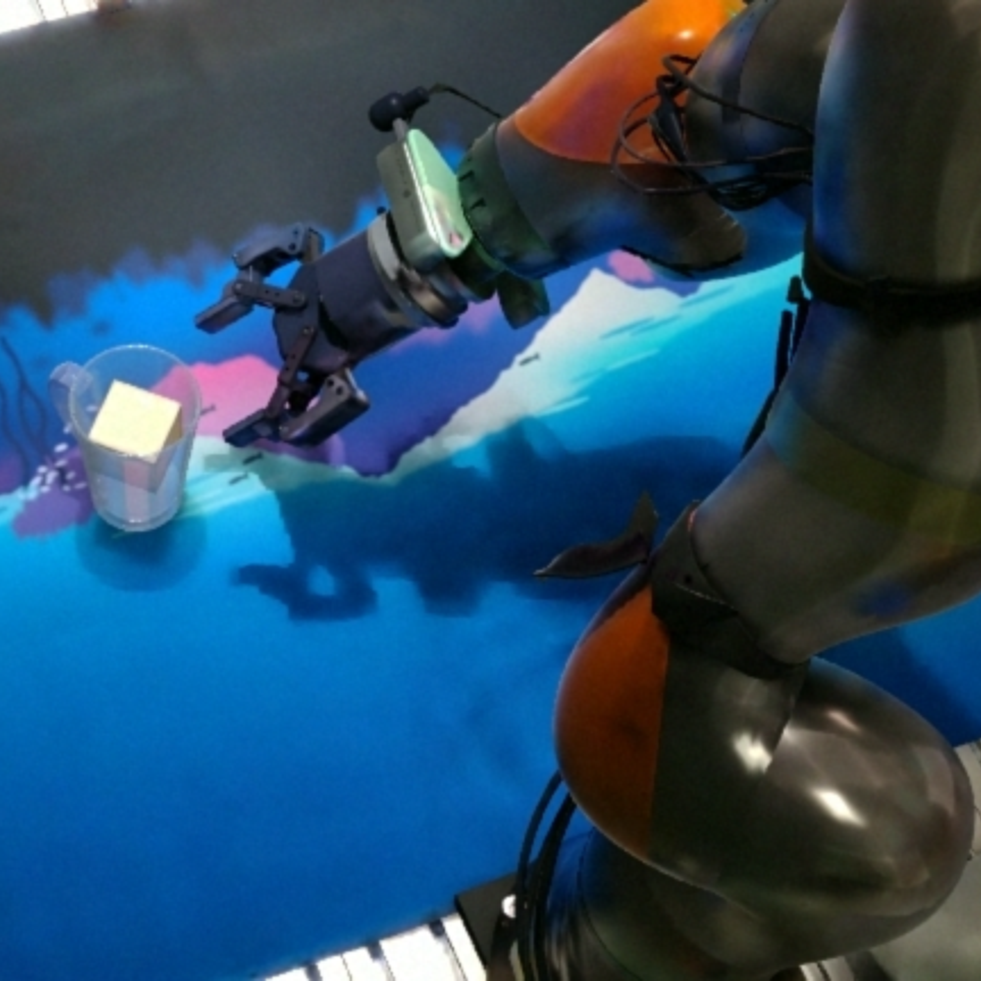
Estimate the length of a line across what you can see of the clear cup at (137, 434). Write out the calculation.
Physical size ≈ 8.7 cm
Endpoints: (82, 457), (199, 409)
Size in pixels = √((199 − 82)² + (457 − 409)²) = 126 px
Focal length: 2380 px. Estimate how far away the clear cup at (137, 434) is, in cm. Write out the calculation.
Distance = focal length × physical size / size in pixels = 2380 × 8.7 / 126 = 164.3 cm
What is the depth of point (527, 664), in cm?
167.9
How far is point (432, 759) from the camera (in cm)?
164.3
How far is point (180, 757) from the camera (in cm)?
164.0
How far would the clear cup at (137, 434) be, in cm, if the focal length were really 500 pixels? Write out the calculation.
Distance = focal length × physical size / size in pixels = 500 × 8.7 / 126 = 34.5 cm
